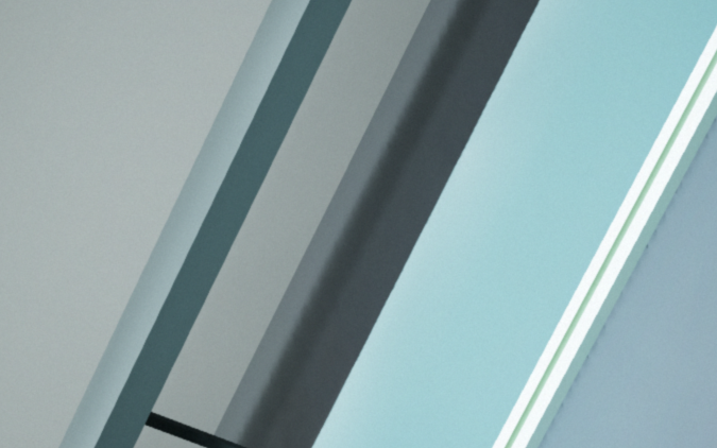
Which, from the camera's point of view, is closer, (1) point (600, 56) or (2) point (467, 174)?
(1) point (600, 56)

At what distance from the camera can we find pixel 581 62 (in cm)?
77.2

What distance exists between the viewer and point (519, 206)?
2.495 feet

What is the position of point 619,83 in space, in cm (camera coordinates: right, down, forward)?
(18.7, -10.1, 69.3)

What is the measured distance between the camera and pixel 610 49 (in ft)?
2.40

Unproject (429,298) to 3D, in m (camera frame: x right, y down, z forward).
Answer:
(0.063, 0.066, 0.854)

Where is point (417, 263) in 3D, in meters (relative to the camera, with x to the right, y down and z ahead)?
(0.057, 0.038, 0.922)

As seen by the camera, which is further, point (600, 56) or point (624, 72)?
point (600, 56)

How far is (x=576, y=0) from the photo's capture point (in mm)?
841

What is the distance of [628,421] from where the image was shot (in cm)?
51.4

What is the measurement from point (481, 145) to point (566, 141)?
0.571 feet

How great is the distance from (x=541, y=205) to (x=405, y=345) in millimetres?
205

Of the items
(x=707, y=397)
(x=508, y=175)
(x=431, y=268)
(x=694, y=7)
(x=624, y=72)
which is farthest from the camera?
(x=431, y=268)

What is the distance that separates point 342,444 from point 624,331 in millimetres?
407

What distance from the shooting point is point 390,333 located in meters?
0.91

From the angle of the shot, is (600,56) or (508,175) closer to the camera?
(600,56)

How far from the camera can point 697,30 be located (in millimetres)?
623

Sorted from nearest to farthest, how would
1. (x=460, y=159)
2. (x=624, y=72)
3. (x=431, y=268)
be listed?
(x=624, y=72)
(x=431, y=268)
(x=460, y=159)

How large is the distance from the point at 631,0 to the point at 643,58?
81mm

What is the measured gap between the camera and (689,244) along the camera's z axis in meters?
0.53

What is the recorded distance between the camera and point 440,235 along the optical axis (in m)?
0.90

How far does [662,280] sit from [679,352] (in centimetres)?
5.6

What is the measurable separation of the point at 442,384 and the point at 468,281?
0.299ft
